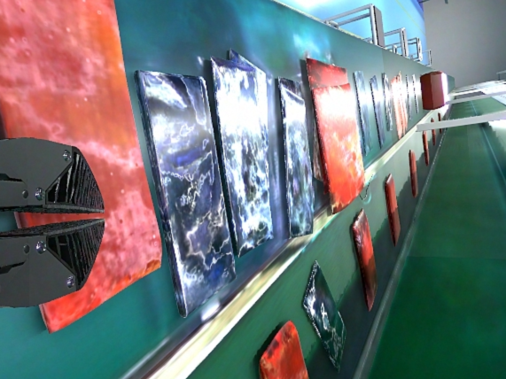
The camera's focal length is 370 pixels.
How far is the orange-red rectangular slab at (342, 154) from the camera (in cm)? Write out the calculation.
Actual span: about 21.0 cm
Endpoints: (331, 85), (350, 204)
Apparent span = sqrt((350 - 331)^2 + (204 - 85)^2) = 121 px
Depth = focal length * actual span / apparent span = 370 * 21.0 / 121 = 64.2 cm
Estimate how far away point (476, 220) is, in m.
1.462
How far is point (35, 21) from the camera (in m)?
0.193
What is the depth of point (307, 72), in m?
0.561
